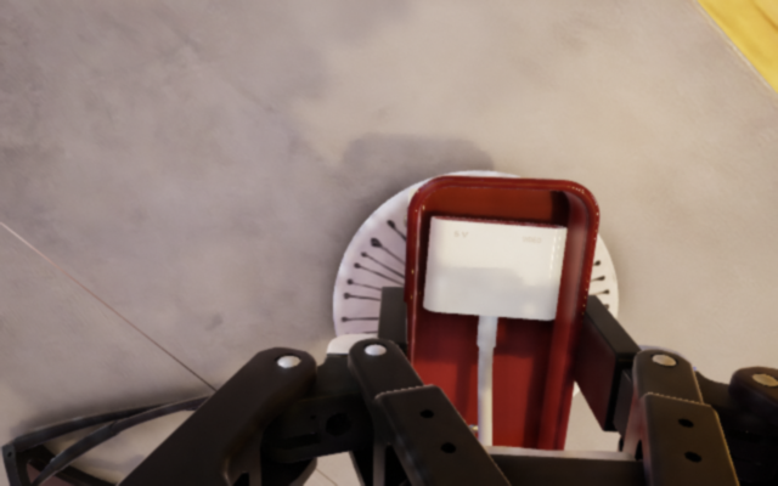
Q: What's the offset between my fingertips and the black sunglasses, per axis of my own frame?
(a) right 174 millimetres, up 83 millimetres, forward 33 millimetres (b) left 174 millimetres, up 83 millimetres, forward 33 millimetres (c) left 174 millimetres, down 83 millimetres, forward 33 millimetres (d) right 174 millimetres, down 83 millimetres, forward 33 millimetres
A: c
